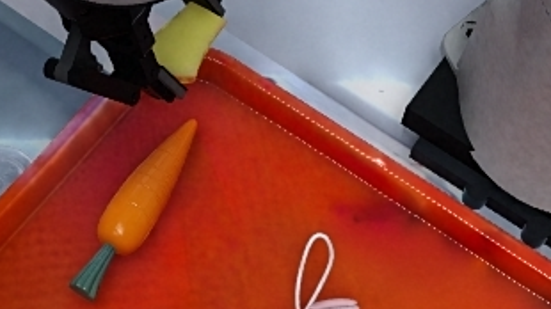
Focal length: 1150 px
What's the depth to the spot at (107,20), in cm? No need to be exact.
61
Is the carrot located at (130,203) less than 30 centimetres out from the lens? True or false?
false
Range to the spot at (6,150), in cm? No need to be exact.
80
Guess how far the spot at (68,231) is from the lens. Give it in cm. No need to be exact.
71
Give me the range from the camera to the spot at (477,119). Give it in cm. No need to be exact.
71
